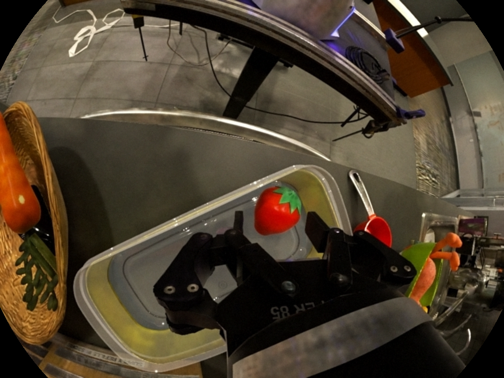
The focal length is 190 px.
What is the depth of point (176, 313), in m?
0.07
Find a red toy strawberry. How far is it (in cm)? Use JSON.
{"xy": [277, 205], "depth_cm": 16.0}
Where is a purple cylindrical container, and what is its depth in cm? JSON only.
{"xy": [463, 226], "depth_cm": 48.0}
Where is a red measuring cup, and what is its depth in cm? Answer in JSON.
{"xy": [373, 225], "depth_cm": 24.5}
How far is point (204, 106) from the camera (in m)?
1.03
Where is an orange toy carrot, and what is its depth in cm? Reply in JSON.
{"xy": [46, 251], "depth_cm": 8.9}
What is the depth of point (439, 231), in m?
0.57
